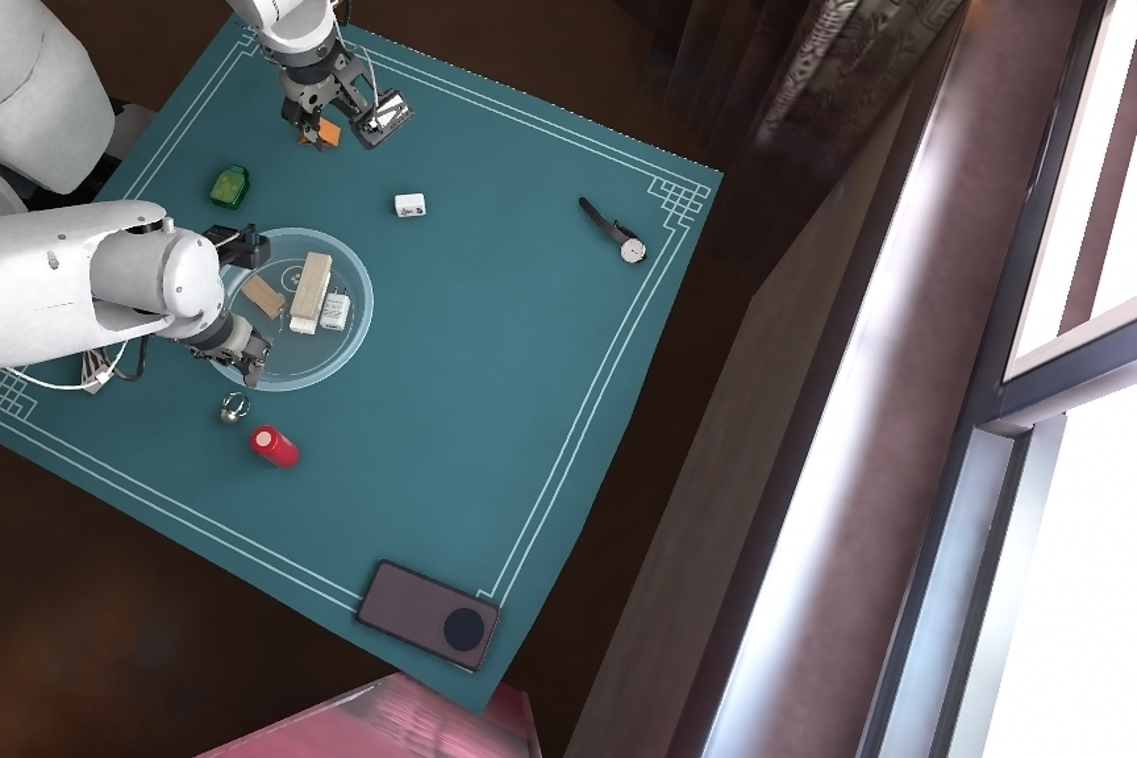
<question>What's the range from the camera to the wristwatch in m?</question>
<answer>1.012</answer>
<question>Do you know how wide the phone is in m?</question>
<answer>0.077</answer>
<question>So how long's the phone in m?</question>
<answer>0.157</answer>
<question>I'd like to know the distance between the wristwatch @ (633, 244) and the red cylindrical container @ (271, 437). Use m.</question>
<answer>0.535</answer>
